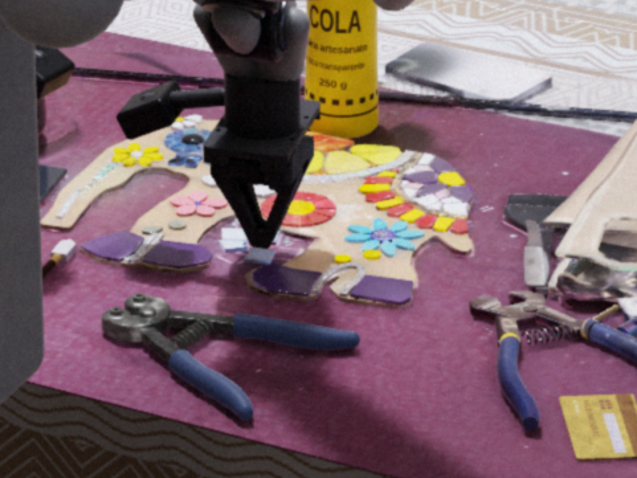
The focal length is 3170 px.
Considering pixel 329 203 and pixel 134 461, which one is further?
pixel 329 203

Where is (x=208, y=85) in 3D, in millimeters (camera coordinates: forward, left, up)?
(2726, 94, 132)

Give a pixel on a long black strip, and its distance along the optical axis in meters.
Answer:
(552, 109), 2.680 meters

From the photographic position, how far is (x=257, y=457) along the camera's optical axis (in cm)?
220.8

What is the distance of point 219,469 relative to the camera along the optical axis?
222.8cm

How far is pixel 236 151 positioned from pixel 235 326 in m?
0.131

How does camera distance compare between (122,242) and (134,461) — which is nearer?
(134,461)

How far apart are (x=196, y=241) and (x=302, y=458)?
314 mm

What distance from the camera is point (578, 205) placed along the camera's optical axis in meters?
2.463

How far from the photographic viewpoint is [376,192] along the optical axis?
253.3cm

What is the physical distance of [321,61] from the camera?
8.548ft

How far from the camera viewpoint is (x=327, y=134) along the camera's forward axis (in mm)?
2629

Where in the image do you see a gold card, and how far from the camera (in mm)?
(607, 434), 2196 mm

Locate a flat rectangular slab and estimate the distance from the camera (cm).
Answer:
(481, 78), 273.2 cm

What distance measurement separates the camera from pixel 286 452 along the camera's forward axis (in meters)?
2.195

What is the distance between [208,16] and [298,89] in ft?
0.333

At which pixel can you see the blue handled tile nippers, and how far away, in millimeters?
(134,321), 2313 millimeters

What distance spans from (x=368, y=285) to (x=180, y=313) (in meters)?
0.151

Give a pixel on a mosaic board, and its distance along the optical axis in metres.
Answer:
(354,221), 2.488 metres

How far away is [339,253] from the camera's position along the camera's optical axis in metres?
2.438

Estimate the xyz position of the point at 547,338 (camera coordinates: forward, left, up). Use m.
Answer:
(2.311, -0.167, -0.072)
